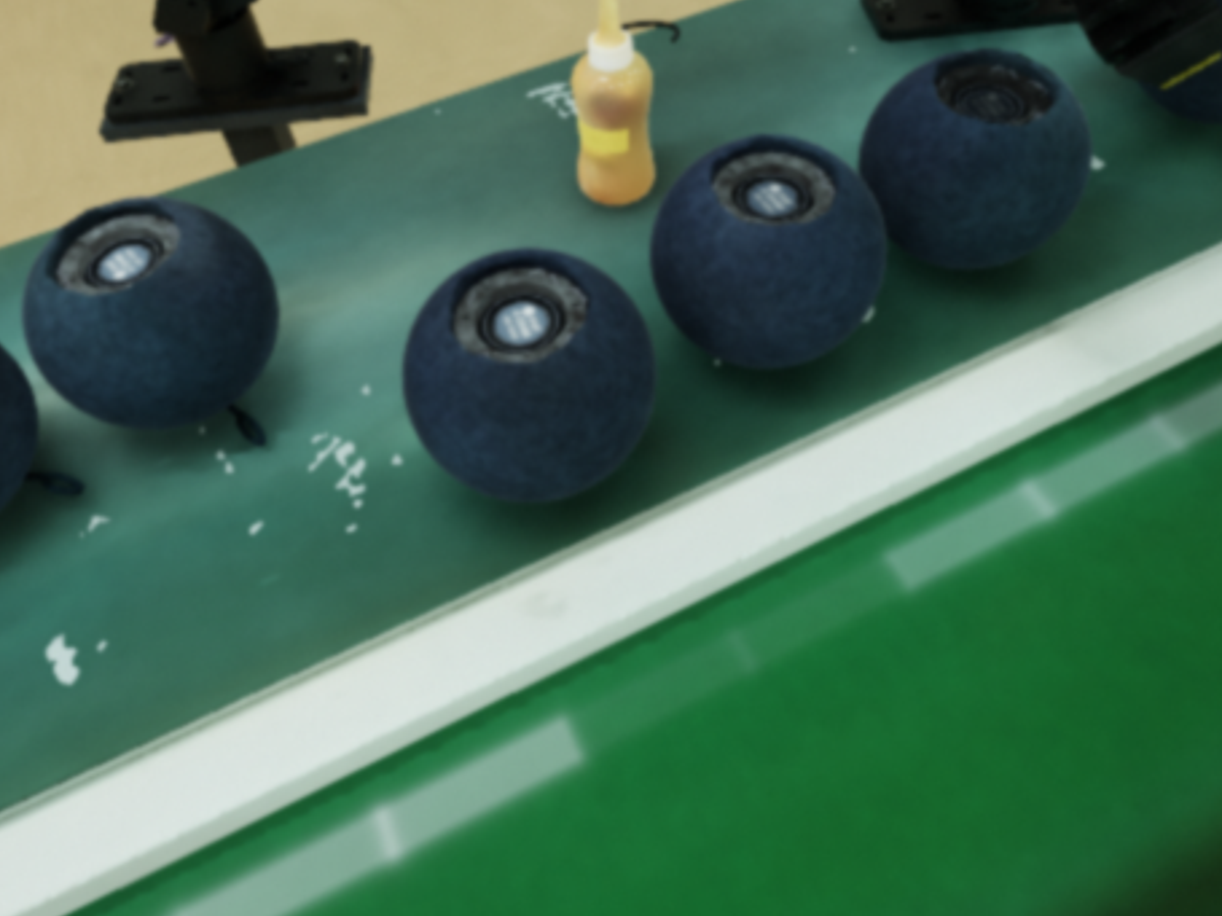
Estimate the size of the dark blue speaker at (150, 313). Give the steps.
Physical size: about 12.6 cm
Edge pixels: (136, 429), (165, 196)
Size in pixels = sqrt((165 - 136)^2 + (429 - 196)^2) = 235 px
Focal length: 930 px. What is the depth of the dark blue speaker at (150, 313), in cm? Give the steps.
Depth = focal length * physical size / size in pixels = 930 * 12.6 / 235 = 49.9 cm
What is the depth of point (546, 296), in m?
0.47
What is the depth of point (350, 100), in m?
0.74
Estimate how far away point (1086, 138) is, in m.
0.52
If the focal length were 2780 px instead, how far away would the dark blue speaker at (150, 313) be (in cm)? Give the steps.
Depth = focal length * physical size / size in pixels = 2780 * 12.6 / 235 = 149.1 cm
